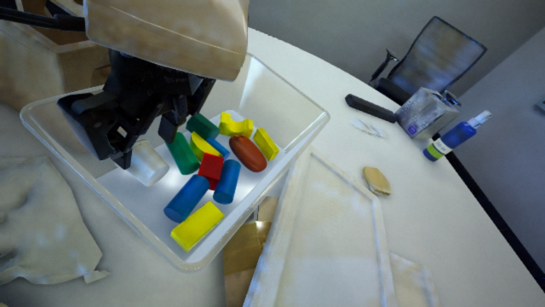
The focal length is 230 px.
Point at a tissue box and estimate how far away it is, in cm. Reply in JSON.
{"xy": [436, 111], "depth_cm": 71.2}
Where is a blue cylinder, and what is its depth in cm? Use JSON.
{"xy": [183, 202], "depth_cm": 27.9}
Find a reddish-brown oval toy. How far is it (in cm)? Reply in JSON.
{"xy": [253, 153], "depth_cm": 39.2}
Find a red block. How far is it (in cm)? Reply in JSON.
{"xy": [215, 163], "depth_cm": 33.4}
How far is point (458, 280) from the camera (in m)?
0.437
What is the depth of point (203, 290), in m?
0.258
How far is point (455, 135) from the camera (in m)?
0.665
